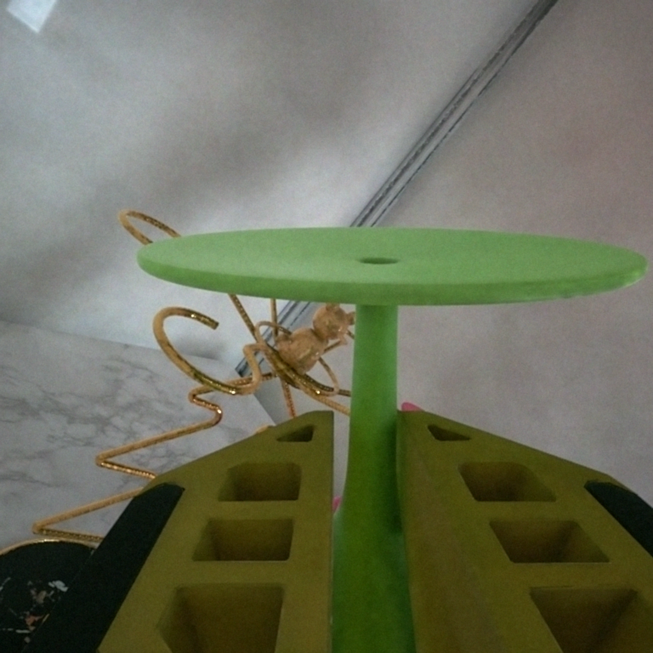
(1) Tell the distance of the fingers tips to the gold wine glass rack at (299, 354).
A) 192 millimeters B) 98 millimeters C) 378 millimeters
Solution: A) 192 millimeters
